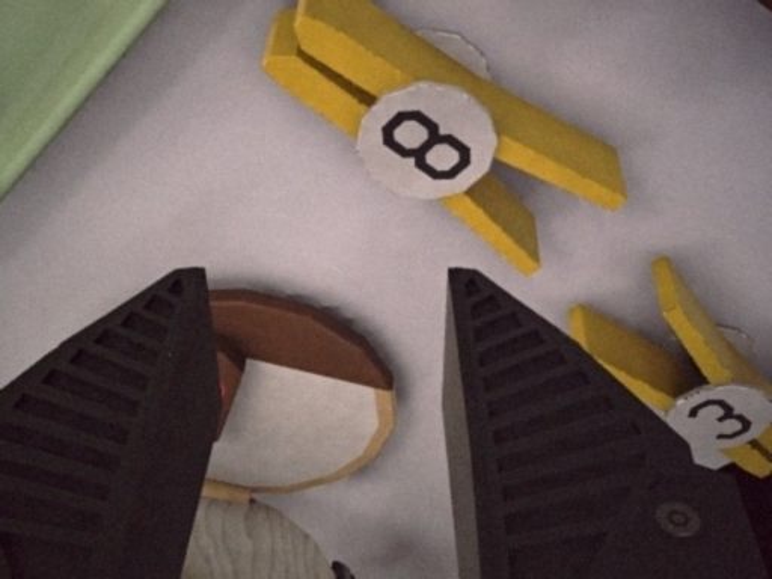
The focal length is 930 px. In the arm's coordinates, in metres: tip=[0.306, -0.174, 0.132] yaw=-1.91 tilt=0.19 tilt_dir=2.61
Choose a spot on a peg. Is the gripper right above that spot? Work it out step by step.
Peg: at (395, 83)
Where the gripper would land: (355, 93)
Gap right in the picture ≈ 0.008 m
Gap up in the picture ≈ 0.016 m
Picture right, in the arm's axes = (cos(yaw), sin(yaw)) = (cos(-1.91), sin(-1.91)) = (-0.333, -0.943)
Picture up, in the arm's axes = (-sin(yaw), cos(yaw)) = (0.943, -0.333)
Move = gap right × picture right + gap up × picture up = 0.008 × (-0.333, -0.943) + 0.016 × (0.943, -0.333) = (0.012, -0.013) m
New position = tip + move = (0.306, -0.174) + (0.012, -0.013) = (0.318, -0.187) m
Distance to move = √(0.012² + (-0.013)²) = 0.018 m
Lined up (within 0.02 m)? 0.018 < 0.02, so yes
